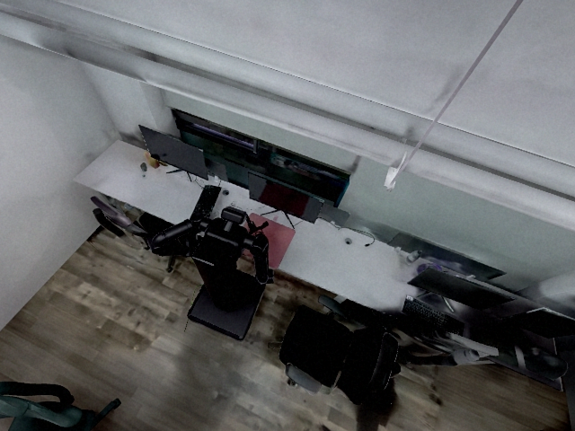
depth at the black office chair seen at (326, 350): 2.11 m
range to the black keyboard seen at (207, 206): 2.15 m
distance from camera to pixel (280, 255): 2.18 m
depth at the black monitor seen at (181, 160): 2.29 m
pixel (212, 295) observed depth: 2.04 m
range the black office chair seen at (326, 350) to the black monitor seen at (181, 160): 2.04 m
